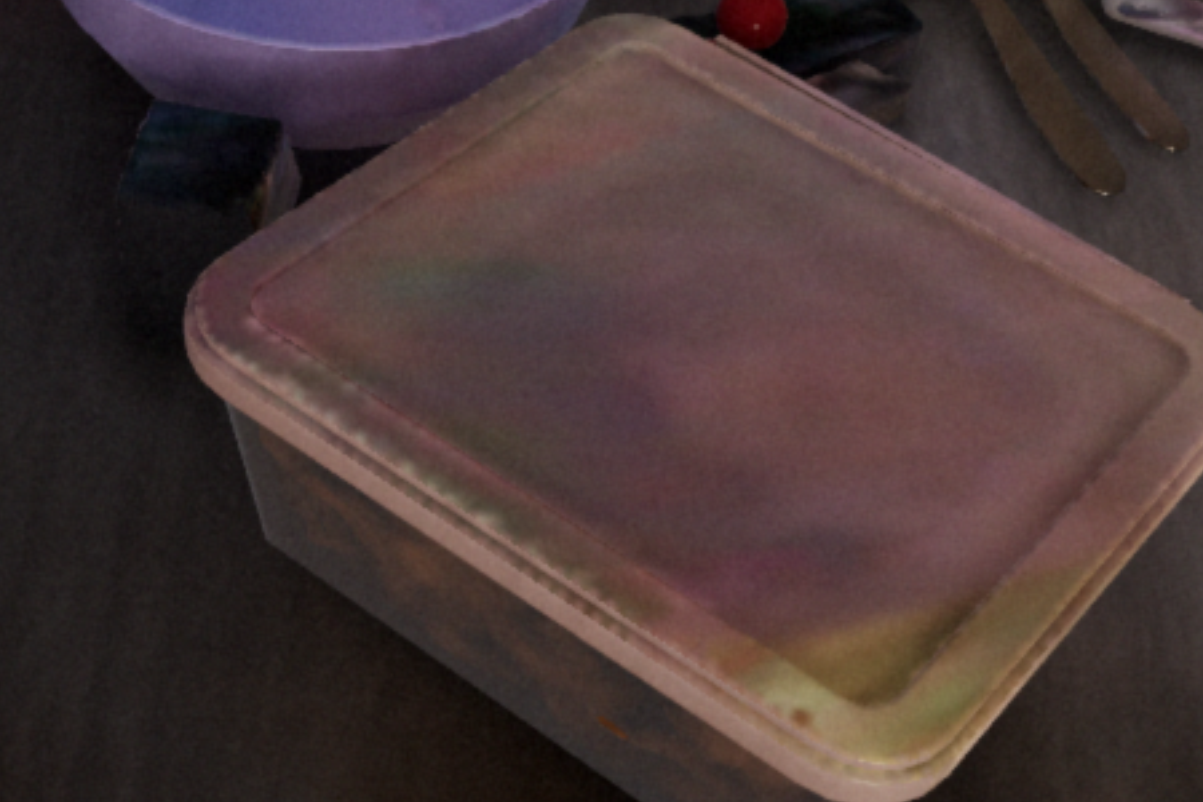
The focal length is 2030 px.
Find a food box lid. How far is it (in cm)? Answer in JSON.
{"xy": [688, 413], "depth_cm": 35.7}
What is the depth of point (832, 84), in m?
0.51
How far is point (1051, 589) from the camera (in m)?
0.33
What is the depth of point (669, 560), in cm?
33.5
